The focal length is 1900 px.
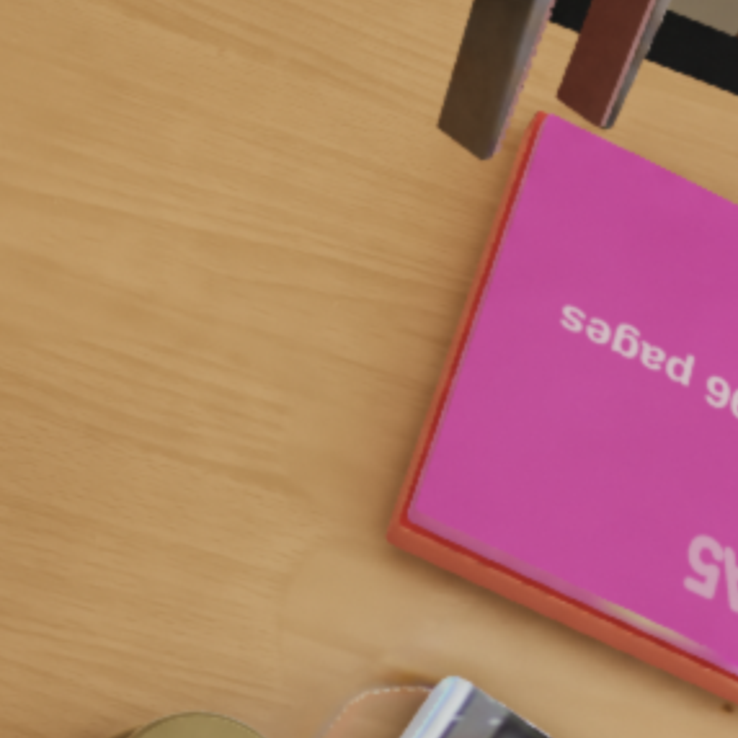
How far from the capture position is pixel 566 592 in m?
0.668

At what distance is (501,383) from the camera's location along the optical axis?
698mm

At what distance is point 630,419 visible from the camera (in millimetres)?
710

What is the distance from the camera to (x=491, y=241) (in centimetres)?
74.5

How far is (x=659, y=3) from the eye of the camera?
57.1 centimetres

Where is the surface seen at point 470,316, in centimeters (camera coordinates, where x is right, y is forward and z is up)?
(3.9, 71.9, 2.0)

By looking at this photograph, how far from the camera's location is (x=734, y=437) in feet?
2.370

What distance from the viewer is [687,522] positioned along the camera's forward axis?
694 millimetres

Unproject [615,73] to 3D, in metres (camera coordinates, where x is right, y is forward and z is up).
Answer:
(0.076, 0.583, 0.091)

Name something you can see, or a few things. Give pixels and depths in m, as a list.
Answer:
- magenta notebook (648, 380): 0.722 m

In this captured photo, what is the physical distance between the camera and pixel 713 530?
0.697 meters
